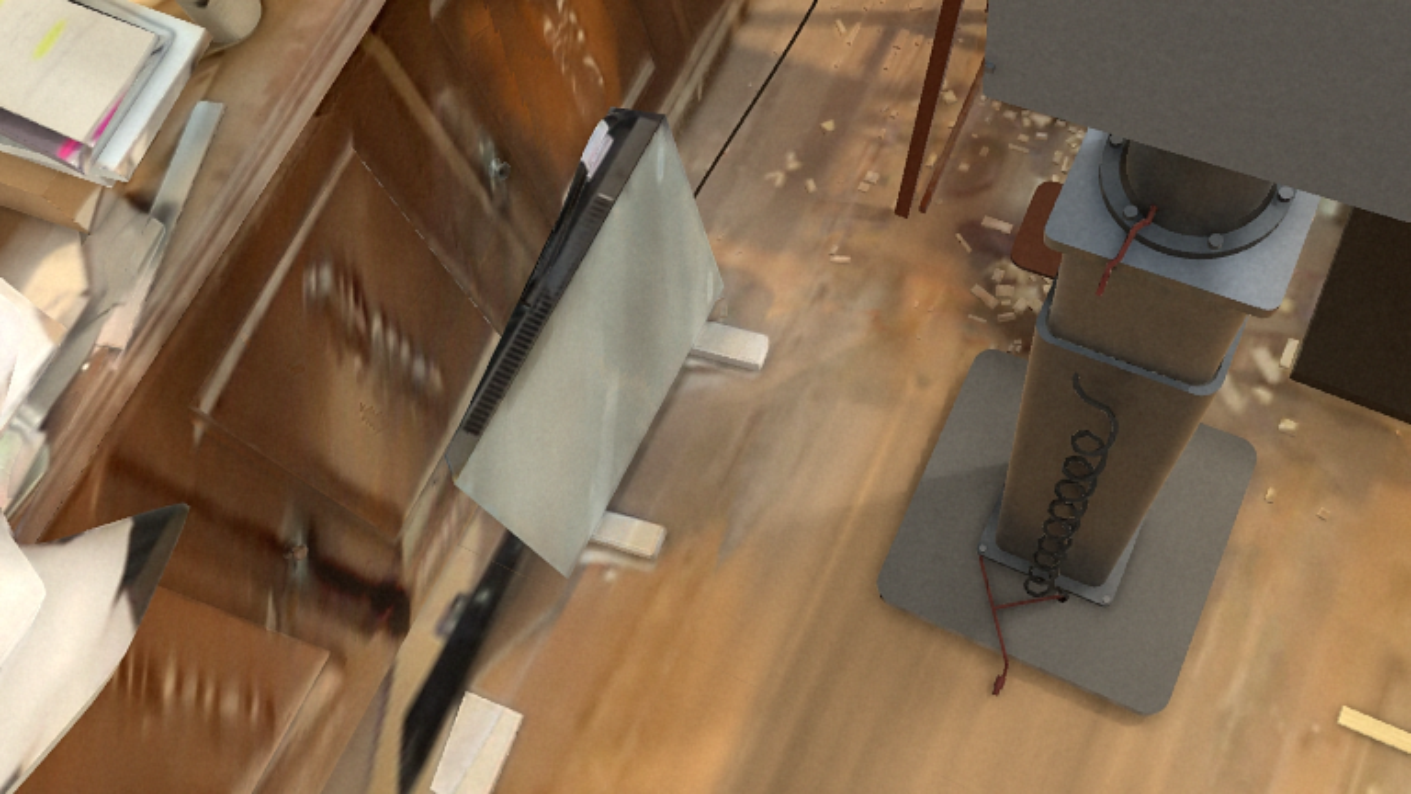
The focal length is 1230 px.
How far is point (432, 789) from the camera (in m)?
1.808
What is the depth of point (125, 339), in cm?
115.7
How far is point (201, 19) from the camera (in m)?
1.237
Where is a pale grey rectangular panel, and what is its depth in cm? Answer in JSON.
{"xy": [544, 405], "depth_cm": 153.8}
